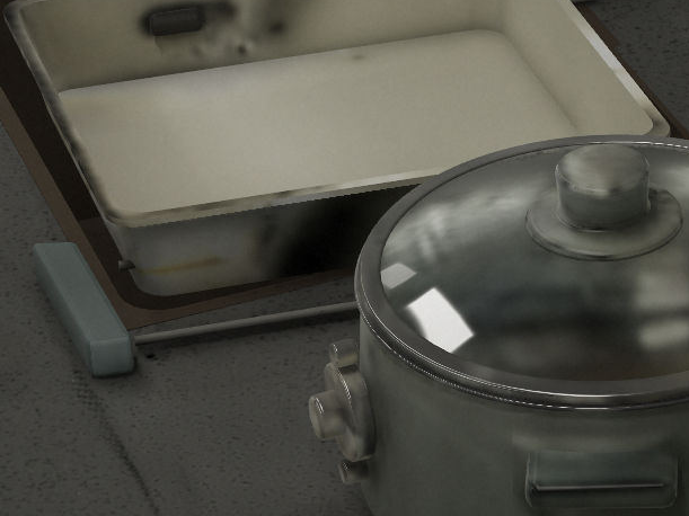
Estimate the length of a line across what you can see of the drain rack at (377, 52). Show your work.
True size ≈ 30.9 cm
Opposite edges: (68, 151), (622, 66)
Apparent size = √((622 − 68)² + (151 − 66)²) = 560 px
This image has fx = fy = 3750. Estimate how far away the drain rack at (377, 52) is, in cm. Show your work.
Distance = focal length × true size / apparent size = 3750 × 30.9 / 560 = 206.9 cm
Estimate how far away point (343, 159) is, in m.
2.118
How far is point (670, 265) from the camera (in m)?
1.719
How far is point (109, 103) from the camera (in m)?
2.187
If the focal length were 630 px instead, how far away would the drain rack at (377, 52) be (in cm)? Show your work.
Distance = focal length × true size / apparent size = 630 × 30.9 / 560 = 34.8 cm
